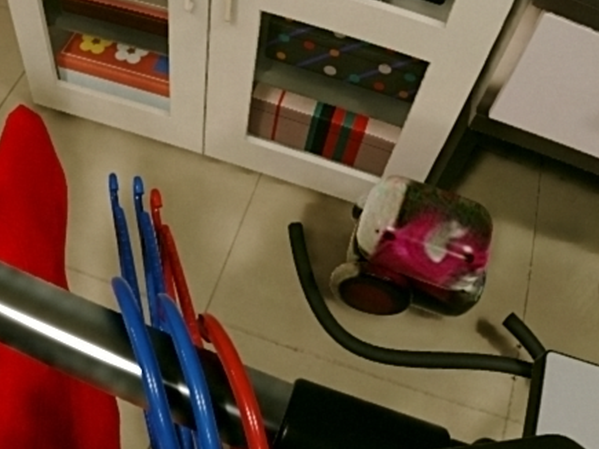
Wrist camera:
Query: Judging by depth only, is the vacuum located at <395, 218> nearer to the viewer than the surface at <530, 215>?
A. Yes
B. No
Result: A. Yes
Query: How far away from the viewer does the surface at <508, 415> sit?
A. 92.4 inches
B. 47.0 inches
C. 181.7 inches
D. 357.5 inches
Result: B. 47.0 inches
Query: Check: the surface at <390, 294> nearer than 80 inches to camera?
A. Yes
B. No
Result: A. Yes
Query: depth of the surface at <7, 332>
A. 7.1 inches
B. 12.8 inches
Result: A. 7.1 inches
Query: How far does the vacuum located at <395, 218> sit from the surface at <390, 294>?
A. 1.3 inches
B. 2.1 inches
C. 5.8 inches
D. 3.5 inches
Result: C. 5.8 inches
